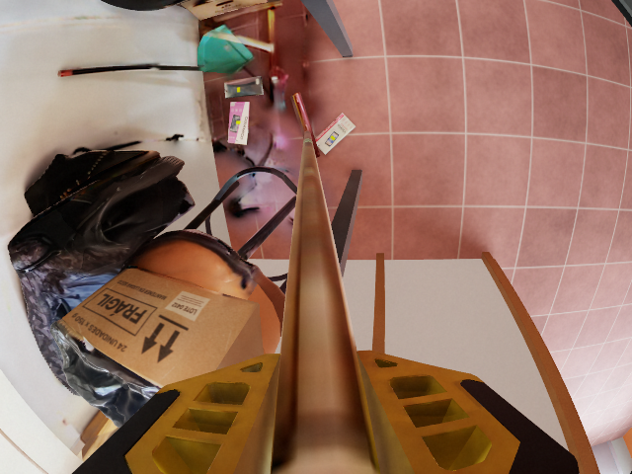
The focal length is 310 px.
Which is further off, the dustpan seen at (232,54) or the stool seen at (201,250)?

dustpan

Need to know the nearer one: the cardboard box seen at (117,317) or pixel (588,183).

cardboard box seen at (117,317)

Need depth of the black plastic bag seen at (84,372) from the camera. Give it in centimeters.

40.0

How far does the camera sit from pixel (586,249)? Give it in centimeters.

113.8

